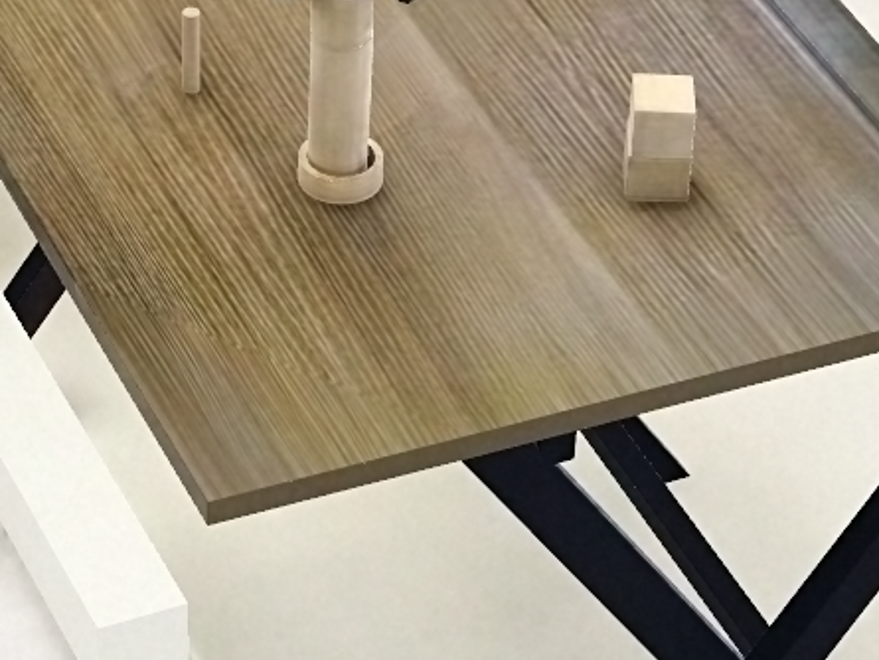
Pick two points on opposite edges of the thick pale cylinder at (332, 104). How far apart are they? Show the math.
Actual span ~ 2.9 cm
Endpoints: (308, 104), (369, 106)
Span in the image = sqrt((369 - 308)**2 + (106 - 104)**2) = 61 px
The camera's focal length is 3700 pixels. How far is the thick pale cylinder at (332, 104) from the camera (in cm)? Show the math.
Distance from the camera = focal length * actual span / span in the image = 3700 * 2.9 / 61 = 175.9 cm
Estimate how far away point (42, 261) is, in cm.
233.4
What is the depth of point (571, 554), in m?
1.738
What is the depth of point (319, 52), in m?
1.727
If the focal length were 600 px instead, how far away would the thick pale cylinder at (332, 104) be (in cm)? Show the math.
Distance from the camera = focal length * actual span / span in the image = 600 * 2.9 / 61 = 28.5 cm
